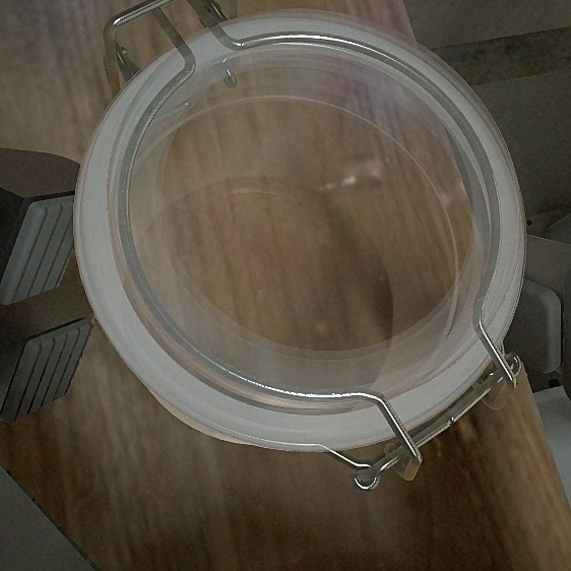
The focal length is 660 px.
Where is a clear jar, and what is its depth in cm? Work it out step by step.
Location: (350, 290)
Edge pixels: (74, 200), (523, 278)
Apparent span = √((523 - 74)² + (278 - 200)²) = 456 px
Actual span ≈ 7.4 cm
Depth = focal length × actual span / apparent span = 660 × 7.4 / 456 = 10.7 cm
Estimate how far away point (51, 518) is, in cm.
6.1
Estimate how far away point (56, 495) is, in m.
0.175
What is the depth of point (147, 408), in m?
0.185
